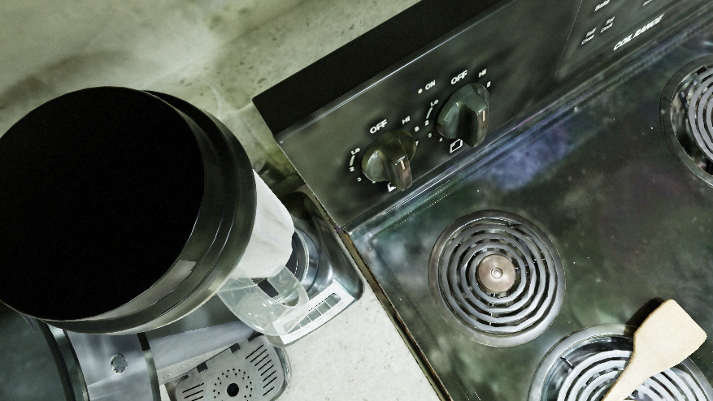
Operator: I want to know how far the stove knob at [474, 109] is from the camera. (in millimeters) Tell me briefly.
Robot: About 249 millimetres from the camera.
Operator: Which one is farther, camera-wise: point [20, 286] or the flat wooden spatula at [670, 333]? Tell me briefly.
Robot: The flat wooden spatula at [670, 333] is the farther one.
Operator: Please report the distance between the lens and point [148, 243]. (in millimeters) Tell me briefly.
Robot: Close to 164 millimetres.
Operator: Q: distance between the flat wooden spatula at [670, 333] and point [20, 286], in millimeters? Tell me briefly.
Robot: Just about 615 millimetres.
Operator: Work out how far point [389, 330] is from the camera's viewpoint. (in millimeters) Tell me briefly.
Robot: The depth is 489 millimetres.
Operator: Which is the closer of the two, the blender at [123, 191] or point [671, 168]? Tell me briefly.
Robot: The blender at [123, 191] is closest.
